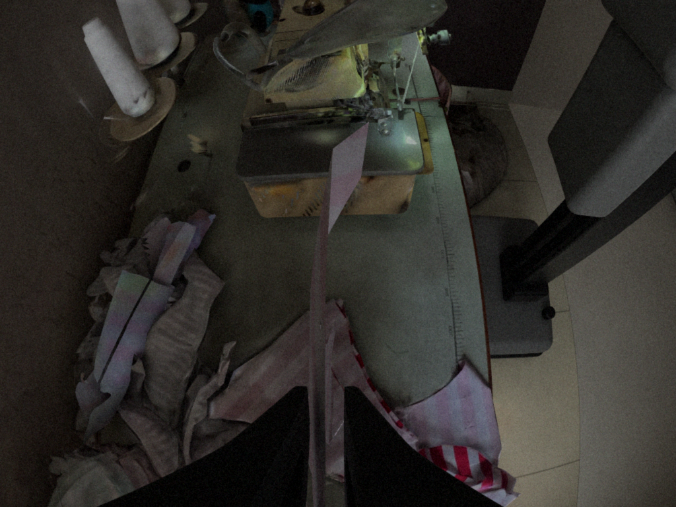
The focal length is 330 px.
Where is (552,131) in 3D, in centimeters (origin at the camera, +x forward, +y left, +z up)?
(45.9, -37.2, 21.2)

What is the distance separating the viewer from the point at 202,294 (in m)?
0.38

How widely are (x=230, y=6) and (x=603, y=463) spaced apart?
1.90 metres

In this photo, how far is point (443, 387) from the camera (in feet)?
1.13

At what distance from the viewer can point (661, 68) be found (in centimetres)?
17.4

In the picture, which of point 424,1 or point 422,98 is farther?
point 422,98

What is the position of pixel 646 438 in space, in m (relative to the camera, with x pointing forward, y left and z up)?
(0.806, -1.333, -0.800)

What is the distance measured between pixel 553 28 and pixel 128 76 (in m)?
1.65

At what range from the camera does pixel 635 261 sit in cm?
111.8

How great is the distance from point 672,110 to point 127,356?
2.233 ft

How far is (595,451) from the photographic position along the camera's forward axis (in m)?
0.84

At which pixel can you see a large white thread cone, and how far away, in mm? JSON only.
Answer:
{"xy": [148, 37], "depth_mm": 361}

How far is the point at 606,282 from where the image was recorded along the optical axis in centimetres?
109.9

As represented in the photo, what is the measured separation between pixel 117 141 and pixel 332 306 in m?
0.35

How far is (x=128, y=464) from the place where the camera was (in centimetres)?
27.4

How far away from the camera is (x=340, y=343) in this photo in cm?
37.0

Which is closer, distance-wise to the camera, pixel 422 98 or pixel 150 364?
pixel 150 364
